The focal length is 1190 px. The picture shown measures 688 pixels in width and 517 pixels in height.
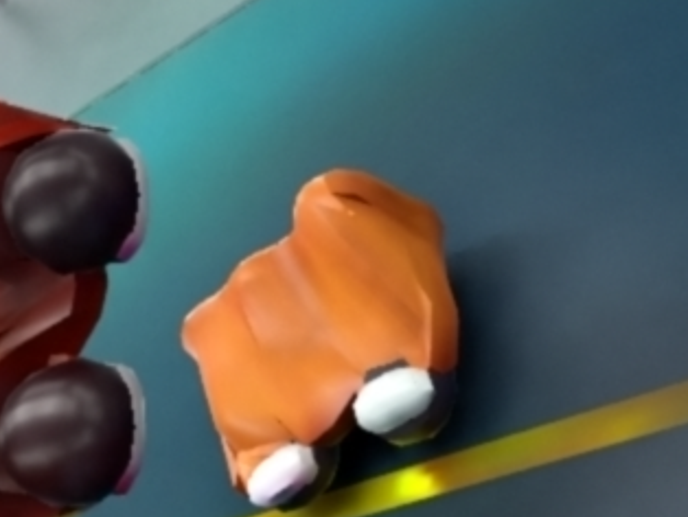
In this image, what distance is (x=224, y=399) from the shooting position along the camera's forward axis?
25.5cm

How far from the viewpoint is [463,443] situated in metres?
0.235

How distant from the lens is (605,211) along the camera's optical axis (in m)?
0.235

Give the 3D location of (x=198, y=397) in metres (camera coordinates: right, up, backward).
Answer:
(-0.037, -0.035, -0.315)

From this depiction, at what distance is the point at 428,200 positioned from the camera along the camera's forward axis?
0.926ft

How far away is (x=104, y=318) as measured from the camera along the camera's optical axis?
1.242 feet

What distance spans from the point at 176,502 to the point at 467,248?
9.7 centimetres

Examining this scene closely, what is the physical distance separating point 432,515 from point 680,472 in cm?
5.5

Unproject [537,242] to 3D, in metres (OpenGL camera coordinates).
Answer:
(0.040, 0.003, -0.246)

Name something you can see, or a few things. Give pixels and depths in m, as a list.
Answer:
- orange wavy slab (20, 423): 0.169 m

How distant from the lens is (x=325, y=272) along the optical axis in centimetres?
23.9

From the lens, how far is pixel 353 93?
33.3 centimetres

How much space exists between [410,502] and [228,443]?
44 millimetres

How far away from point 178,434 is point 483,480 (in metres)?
0.111

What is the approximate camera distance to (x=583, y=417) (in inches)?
8.45
